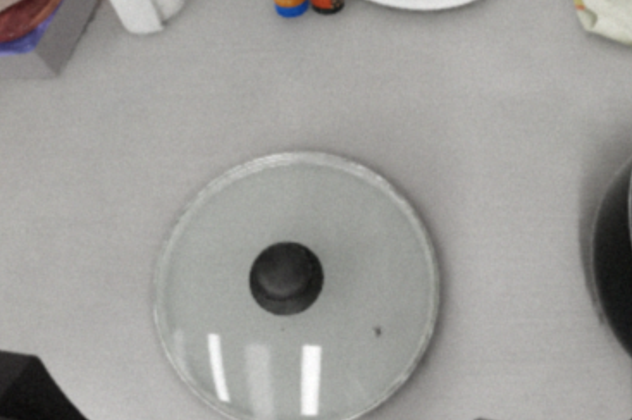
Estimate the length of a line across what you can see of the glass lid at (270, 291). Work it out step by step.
Actual size ≈ 24.3 cm
Opposite edges: (153, 291), (439, 291)
Size in the image = 439 - 153 = 286 px
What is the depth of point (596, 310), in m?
0.383
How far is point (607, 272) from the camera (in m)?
0.339
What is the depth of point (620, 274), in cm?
31.7
